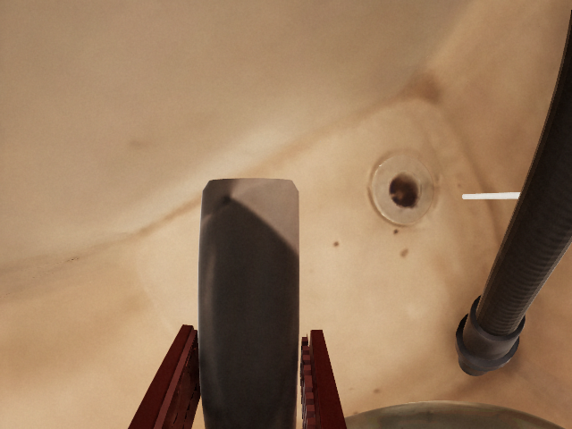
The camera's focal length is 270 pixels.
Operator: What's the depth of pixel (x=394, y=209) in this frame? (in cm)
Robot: 17.9 centimetres from the camera.
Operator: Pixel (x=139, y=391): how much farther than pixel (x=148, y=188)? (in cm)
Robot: The gap is 2.0 centimetres.
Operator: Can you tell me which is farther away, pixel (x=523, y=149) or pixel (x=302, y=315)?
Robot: Pixel (x=302, y=315) is further away.
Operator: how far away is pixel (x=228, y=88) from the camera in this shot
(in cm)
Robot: 8.7 centimetres, roughly.
